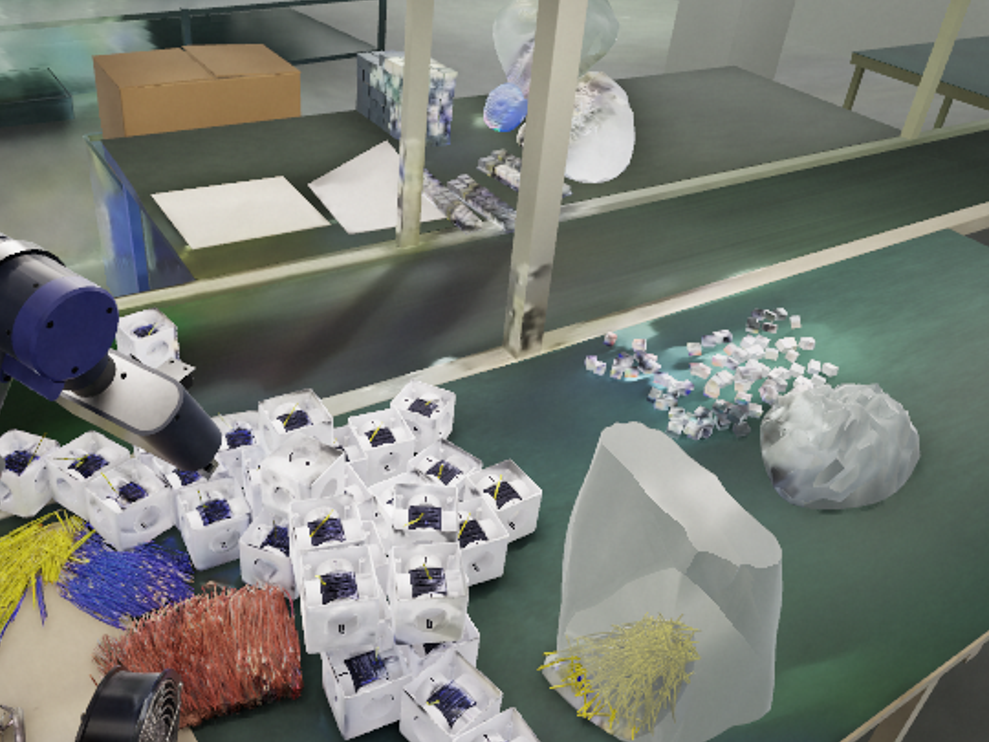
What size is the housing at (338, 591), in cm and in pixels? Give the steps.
Physical size ≈ 10.3 cm
Opposite edges: (333, 549), (345, 648)
Size in the image = √((345 − 333)² + (648 − 549)²) = 100 px
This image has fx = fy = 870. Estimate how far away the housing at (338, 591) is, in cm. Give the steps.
Distance = focal length × physical size / size in the image = 870 × 10.3 / 100 = 89.6 cm
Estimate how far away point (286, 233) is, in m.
1.888
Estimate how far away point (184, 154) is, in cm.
219.7
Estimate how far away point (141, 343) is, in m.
1.422
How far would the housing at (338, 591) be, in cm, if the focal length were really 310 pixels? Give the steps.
Distance = focal length × physical size / size in the image = 310 × 10.3 / 100 = 31.9 cm
